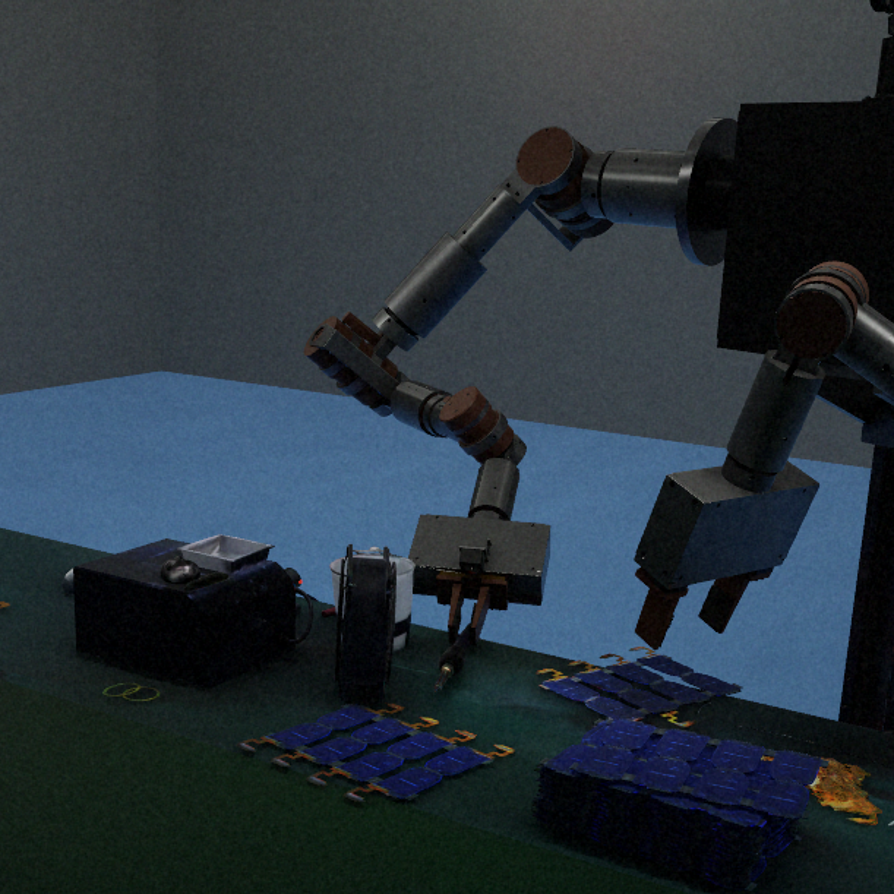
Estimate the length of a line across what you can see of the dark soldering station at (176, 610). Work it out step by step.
Physical span ≈ 22.1 cm
Edge pixels: (73, 588), (295, 636)
Apparent span = √((295 − 73)² + (636 − 588)²) = 227 px
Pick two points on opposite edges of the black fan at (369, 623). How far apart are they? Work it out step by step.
Physical span ≈ 5.4 cm
Edge pixels: (336, 622), (394, 625)
Apparent span = √((394 − 336)² + (625 − 622)²) = 58 px
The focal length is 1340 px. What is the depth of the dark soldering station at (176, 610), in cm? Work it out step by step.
Distance from the camera = focal length × physical span / apparent span = 1340 × 22.1 / 227 = 130.5 cm
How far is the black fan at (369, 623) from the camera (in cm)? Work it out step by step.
Distance from the camera = focal length × physical span / apparent span = 1340 × 5.4 / 58 = 124.8 cm
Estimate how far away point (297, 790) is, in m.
1.050
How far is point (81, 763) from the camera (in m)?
1.084
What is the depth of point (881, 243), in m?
1.416
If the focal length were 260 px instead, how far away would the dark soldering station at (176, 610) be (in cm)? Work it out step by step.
Distance from the camera = focal length × physical span / apparent span = 260 × 22.1 / 227 = 25.3 cm
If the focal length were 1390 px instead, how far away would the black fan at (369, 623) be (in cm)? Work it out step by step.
Distance from the camera = focal length × physical span / apparent span = 1390 × 5.4 / 58 = 129.4 cm
